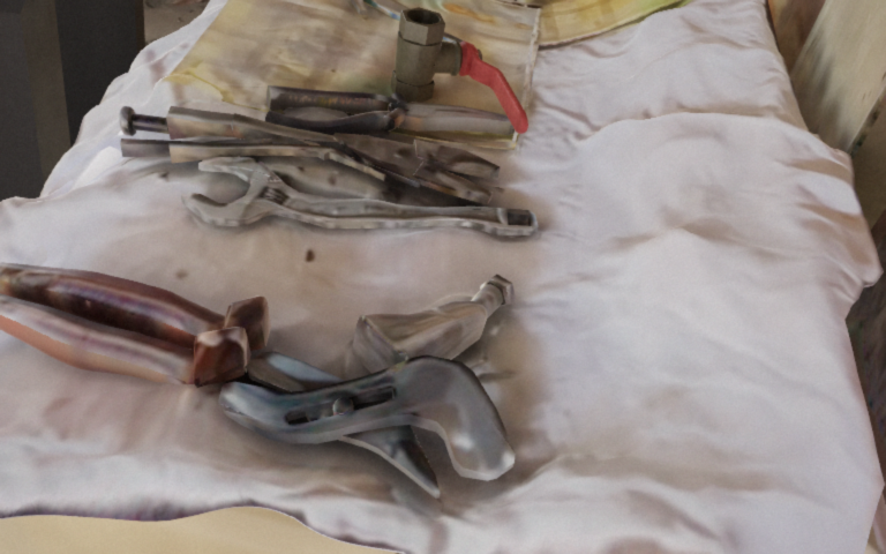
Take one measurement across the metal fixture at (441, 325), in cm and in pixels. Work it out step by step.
Physical span ≈ 7.2 cm
Endpoints: (351, 352), (494, 311)
Span in the image = sqrt((494 - 351)^2 + (352 - 311)^2) = 149 px
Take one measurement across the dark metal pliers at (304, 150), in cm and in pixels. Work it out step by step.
Physical span ≈ 21.7 cm
Endpoints: (120, 127), (498, 176)
Span in the image = sqrt((498 - 120)^2 + (176 - 127)^2) = 381 px
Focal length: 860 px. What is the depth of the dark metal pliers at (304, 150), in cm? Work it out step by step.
Distance from the camera = focal length * physical span / span in the image = 860 * 21.7 / 381 = 49.0 cm
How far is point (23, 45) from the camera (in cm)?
73.9
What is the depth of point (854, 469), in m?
0.310
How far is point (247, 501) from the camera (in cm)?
31.5
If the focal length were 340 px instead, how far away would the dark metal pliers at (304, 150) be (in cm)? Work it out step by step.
Distance from the camera = focal length * physical span / span in the image = 340 * 21.7 / 381 = 19.4 cm
